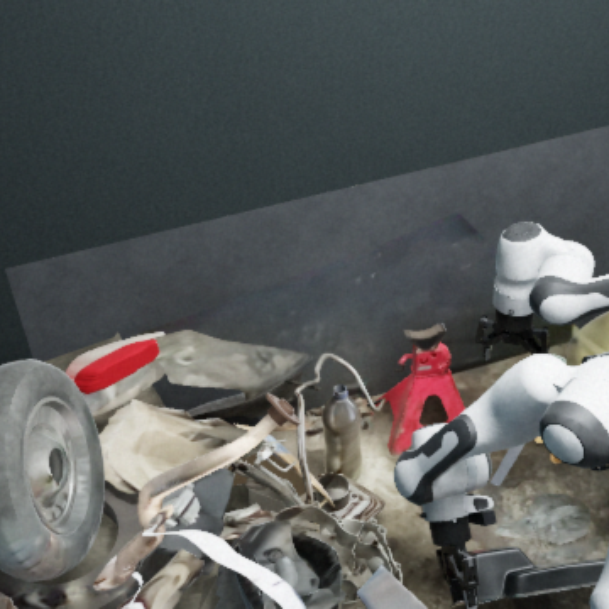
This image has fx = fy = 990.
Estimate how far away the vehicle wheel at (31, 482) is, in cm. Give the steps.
Real size: about 37.6 cm
Edge pixels: (16, 362), (44, 580)
Size in the image = sqrt((44 - 16)^2 + (580 - 362)^2) = 220 px
Depth = focal length * real size / size in the image = 990 * 37.6 / 220 = 169.2 cm
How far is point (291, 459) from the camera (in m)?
2.056
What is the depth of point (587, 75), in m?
2.039
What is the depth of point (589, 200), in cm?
225.3
